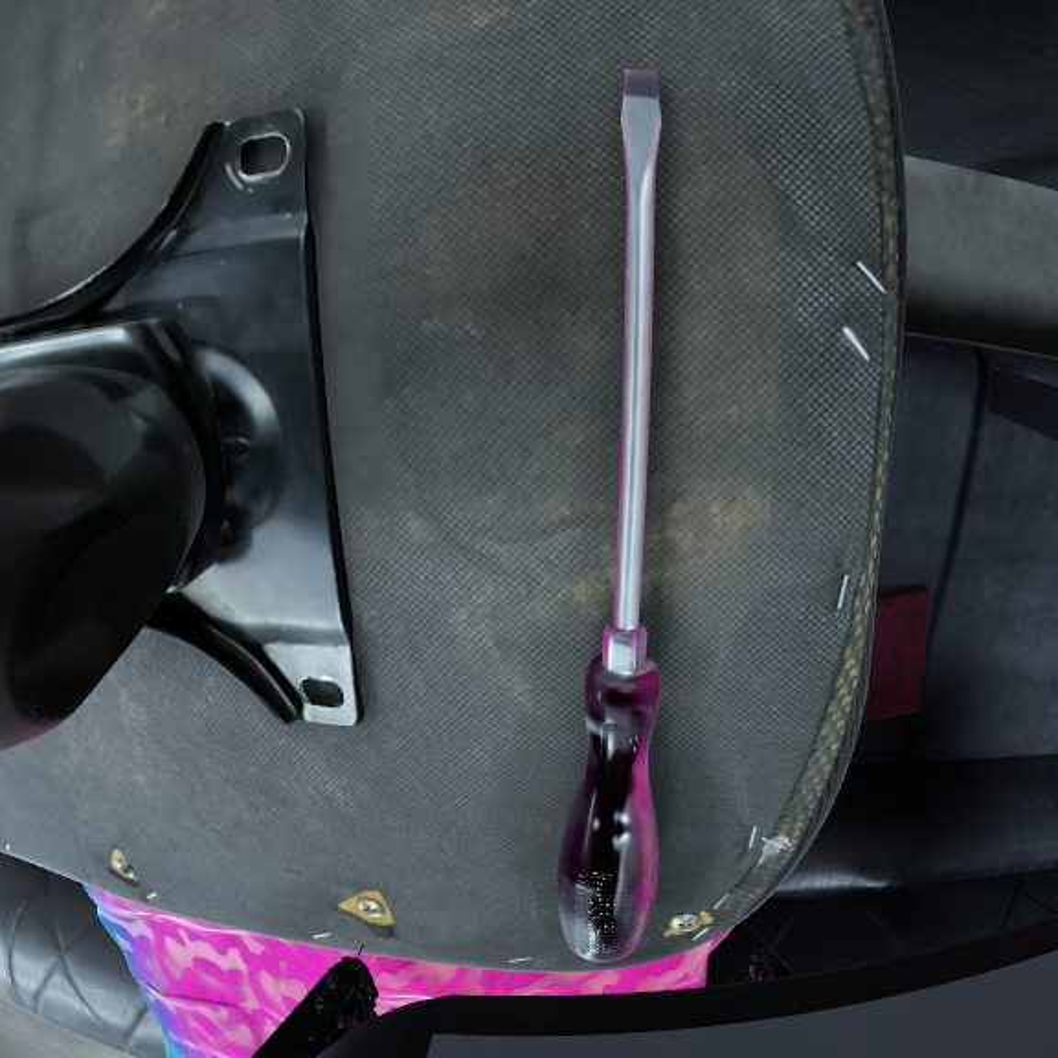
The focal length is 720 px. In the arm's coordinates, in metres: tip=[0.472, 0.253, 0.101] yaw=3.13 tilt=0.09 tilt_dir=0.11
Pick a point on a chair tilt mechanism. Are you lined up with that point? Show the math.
Chair tilt mechanism: at (206, 327)
Spot straight below the gripper: (582, 692)
Error right in the image ~ -0.099 m
Error up in the image ~ 0.100 m
Image right, in the arm's axes = (cos(yaw), sin(yaw)) = (cos(3.13), sin(3.13)) = (-1.000, 0.012)
Image up, in the arm's axes = (-sin(yaw), cos(yaw)) = (-0.012, -1.000)
Move = error right * image right + error up * image up = -0.099 * (-1.000, 0.012) + 0.100 * (-0.012, -1.000) = (0.098, -0.101) m
Goal = tip + move = (0.472, 0.253) + (0.098, -0.101) = (0.570, 0.152) m
Distance to move = sqrt(0.098**2 + (-0.101)**2) = 0.141 m
Lined up (within 0.02 m)? 0.141 >= 0.02, so no
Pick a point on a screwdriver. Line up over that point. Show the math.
Screwdriver: at (607, 919)
Spot straight below the gripper: (582, 692)
Error right in the image ~ 0.011 m
Error up in the image ~ -0.060 m
Image right, in the arm's axes = (cos(yaw), sin(yaw)) = (cos(3.13), sin(3.13)) = (-1.000, 0.012)
Image up, in the arm's axes = (-sin(yaw), cos(yaw)) = (-0.012, -1.000)
Move = error right * image right + error up * image up = 0.011 * (-1.000, 0.012) + (-0.060) * (-0.012, -1.000) = (-0.010, 0.060) m
Goal = tip + move = (0.472, 0.253) + (-0.010, 0.060) = (0.462, 0.313) m
Distance to move = sqrt((-0.010)**2 + 0.060**2) = 0.061 m
Already lined up (within 0.02 m)? 0.061 >= 0.02, so no
